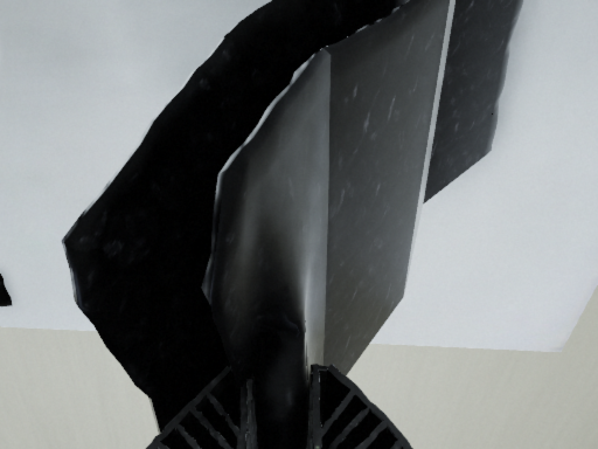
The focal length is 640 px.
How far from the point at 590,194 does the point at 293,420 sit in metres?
0.260

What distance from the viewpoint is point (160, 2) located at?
0.258 meters

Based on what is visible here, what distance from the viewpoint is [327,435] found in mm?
108

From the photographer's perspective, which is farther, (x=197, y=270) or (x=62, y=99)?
(x=62, y=99)

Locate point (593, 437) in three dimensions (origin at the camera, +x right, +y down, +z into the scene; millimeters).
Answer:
(835, 603, 1803)

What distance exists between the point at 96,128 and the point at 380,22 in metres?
0.198

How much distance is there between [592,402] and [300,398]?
5.953ft

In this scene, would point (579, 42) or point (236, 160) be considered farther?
point (579, 42)

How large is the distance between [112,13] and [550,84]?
19.0 cm

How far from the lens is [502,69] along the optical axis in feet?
0.864

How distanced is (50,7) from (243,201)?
20.9cm

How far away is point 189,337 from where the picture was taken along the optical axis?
0.125m

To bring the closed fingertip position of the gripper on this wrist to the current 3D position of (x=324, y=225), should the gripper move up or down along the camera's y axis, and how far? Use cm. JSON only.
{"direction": "up", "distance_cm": 3.5}

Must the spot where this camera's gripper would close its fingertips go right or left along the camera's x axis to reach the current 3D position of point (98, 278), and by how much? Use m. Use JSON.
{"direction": "left", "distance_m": 0.027}

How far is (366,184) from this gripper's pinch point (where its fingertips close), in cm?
5.9

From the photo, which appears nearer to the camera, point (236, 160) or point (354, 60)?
point (236, 160)

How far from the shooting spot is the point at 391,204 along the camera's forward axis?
182 mm

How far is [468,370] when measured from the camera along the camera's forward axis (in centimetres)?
159.8

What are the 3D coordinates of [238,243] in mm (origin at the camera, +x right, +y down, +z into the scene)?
(-9, 3, 94)

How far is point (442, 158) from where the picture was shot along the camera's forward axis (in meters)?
0.267

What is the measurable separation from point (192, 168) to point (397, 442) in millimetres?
59

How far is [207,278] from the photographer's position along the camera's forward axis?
0.303 feet

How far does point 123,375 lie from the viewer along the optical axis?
1.611 metres

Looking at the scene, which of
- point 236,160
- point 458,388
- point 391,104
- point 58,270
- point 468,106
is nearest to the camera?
point 236,160

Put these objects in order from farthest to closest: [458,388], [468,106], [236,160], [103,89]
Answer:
[458,388] > [103,89] > [468,106] > [236,160]

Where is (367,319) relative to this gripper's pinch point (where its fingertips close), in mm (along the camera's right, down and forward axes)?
(26, -4, 84)

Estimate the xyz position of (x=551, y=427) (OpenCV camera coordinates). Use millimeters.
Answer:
(702, 562, 1768)
